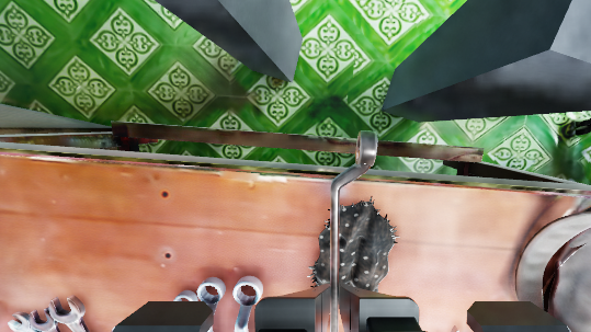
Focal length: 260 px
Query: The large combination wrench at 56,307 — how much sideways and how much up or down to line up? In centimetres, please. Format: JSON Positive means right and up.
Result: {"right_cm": -26.9, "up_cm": -4.3}
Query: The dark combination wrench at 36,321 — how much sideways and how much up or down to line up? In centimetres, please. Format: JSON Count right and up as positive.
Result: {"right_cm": -29.2, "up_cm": -5.9}
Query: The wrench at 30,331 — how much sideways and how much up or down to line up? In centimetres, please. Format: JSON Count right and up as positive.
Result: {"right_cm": -30.4, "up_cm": -7.2}
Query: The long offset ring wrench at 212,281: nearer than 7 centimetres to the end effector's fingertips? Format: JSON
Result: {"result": false}
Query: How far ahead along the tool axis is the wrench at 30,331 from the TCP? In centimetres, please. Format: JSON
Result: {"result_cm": 5.7}
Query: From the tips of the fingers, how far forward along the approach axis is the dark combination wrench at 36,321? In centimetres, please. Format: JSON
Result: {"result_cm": 5.4}
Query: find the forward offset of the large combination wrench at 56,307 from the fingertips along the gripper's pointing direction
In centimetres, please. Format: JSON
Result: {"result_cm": 5.1}
